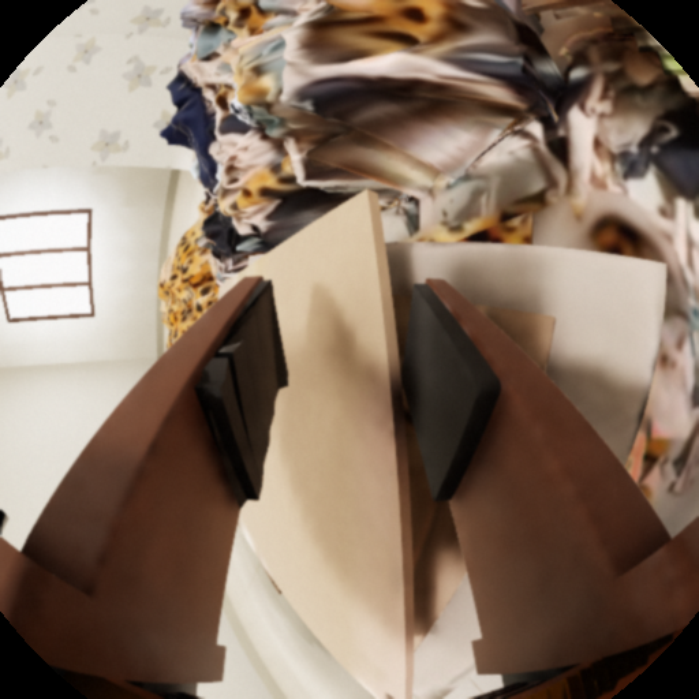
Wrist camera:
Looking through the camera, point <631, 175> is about eight centimetres away.
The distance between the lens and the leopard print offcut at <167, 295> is forty-nine centimetres.
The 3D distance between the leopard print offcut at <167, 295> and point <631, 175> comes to sixty-two centimetres.
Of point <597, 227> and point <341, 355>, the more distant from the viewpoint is point <597, 227>.
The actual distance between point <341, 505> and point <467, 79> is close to sixteen centimetres.
